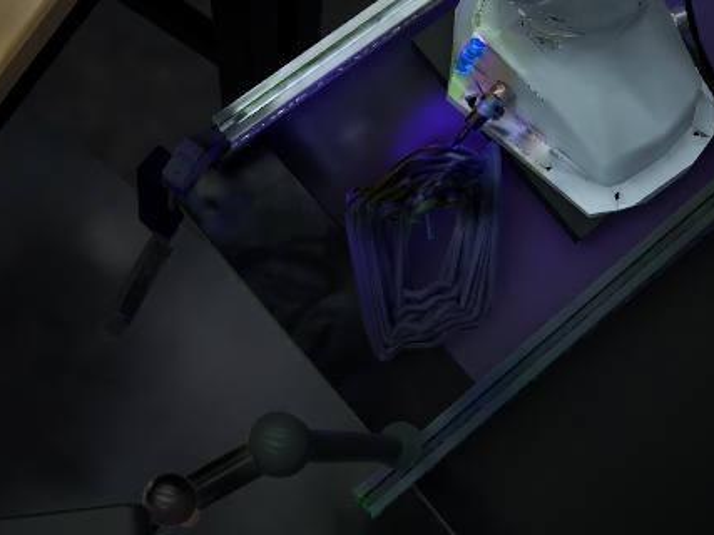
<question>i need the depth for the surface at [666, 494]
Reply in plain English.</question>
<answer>Somewhere near 4.1 ft.</answer>
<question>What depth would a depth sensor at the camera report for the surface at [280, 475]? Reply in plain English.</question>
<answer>Roughly 3.0 ft from the viewpoint.</answer>
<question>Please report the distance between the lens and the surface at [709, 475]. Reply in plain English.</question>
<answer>Looks like 4.1 ft.</answer>
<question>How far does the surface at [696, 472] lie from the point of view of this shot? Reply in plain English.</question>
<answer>Close to 4.1 ft.</answer>
